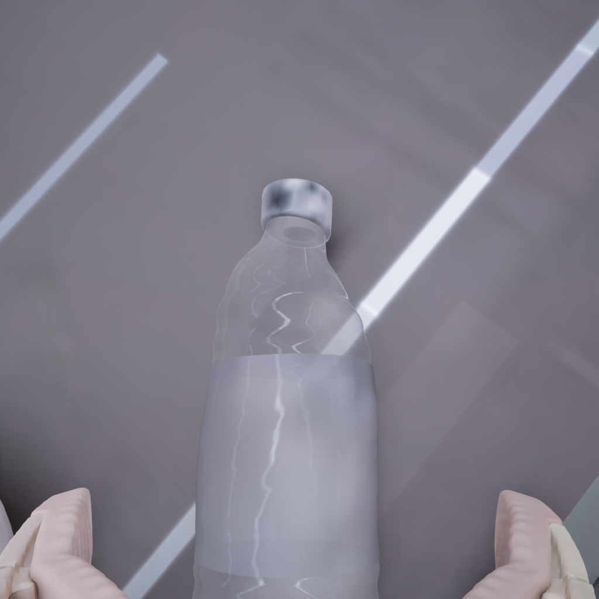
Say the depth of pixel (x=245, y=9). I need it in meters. 0.300 meters
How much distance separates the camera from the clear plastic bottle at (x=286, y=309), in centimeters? 18.1 centimeters
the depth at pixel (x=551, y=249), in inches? 9.3 inches
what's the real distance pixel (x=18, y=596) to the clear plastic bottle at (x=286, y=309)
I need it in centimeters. 10.5 centimeters
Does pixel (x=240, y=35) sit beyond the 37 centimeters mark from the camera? No
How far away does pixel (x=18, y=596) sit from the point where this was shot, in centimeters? 11.5 centimeters
